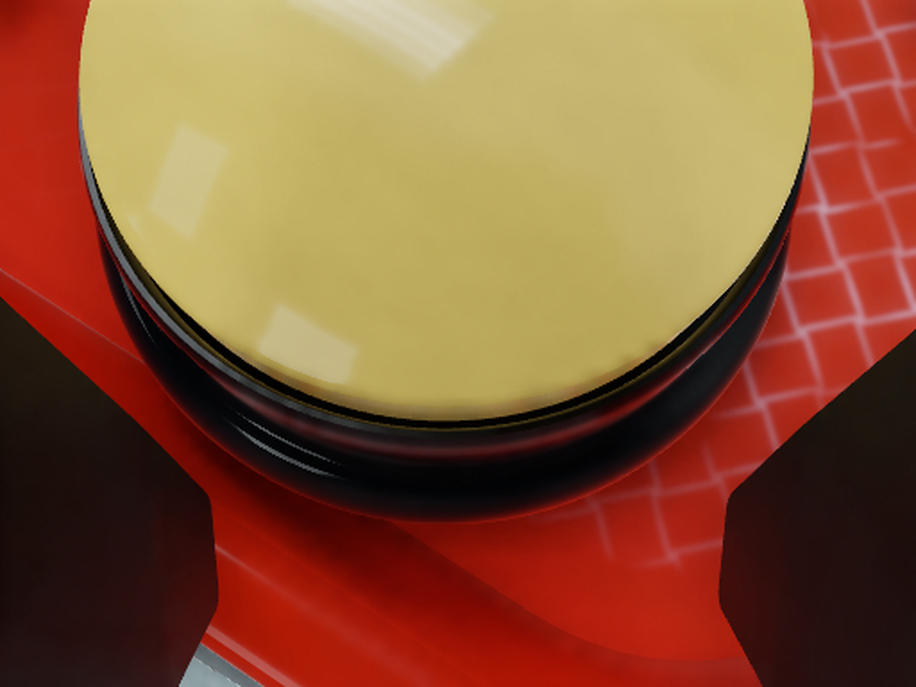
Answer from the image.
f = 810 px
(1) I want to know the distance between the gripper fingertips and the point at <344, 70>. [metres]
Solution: 0.045 metres
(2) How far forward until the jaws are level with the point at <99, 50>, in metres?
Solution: 0.011 metres
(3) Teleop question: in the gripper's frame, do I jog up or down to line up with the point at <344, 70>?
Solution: up
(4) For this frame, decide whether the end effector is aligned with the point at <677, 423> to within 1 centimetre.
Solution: no
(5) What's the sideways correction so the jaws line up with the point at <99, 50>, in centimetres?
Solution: left by 3.5 centimetres
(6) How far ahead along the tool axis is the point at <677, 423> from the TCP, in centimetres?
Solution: 1.5 centimetres
